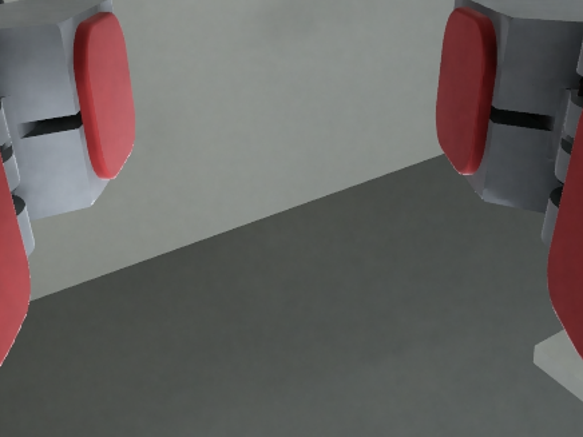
1. Which sits further from the lens, the point at (8, 118) or the point at (126, 78)?
the point at (126, 78)
2. Which sits further from the lens, the point at (14, 225) or the point at (518, 159)?
the point at (518, 159)
3. Could you estimate how far the point at (27, 124) is from the camera in cm?
about 10.5cm
4. Looking at this photo, what's the depth of the point at (499, 63) in cm?
about 10.4cm
5. Work out how far the point at (460, 60) is from the camera's viewpoint. Give it in cm.
about 11.9cm
